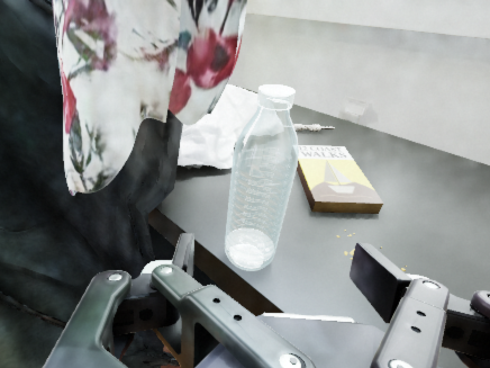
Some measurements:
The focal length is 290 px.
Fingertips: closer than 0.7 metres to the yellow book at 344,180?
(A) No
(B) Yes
B
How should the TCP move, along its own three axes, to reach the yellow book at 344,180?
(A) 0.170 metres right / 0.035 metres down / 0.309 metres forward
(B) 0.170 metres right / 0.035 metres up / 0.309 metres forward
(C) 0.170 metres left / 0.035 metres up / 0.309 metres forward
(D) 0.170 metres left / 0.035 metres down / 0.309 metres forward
A
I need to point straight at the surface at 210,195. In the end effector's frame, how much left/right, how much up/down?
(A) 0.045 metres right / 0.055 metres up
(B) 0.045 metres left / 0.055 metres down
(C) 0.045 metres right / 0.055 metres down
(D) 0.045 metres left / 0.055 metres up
B
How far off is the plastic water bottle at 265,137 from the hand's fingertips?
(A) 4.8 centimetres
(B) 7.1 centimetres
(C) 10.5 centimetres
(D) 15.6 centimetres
C
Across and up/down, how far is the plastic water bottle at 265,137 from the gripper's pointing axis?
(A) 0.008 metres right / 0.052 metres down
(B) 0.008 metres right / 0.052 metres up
B
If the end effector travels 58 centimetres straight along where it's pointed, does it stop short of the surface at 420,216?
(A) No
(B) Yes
A
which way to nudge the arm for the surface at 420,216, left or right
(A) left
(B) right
B
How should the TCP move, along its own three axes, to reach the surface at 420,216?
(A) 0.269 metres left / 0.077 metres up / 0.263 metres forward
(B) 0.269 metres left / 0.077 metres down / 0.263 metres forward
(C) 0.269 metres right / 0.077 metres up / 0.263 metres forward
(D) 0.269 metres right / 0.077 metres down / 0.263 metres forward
D
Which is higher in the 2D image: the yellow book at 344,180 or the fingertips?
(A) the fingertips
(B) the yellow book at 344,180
B
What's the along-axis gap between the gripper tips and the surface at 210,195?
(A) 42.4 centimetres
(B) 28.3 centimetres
B
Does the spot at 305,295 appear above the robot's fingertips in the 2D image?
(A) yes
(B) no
B
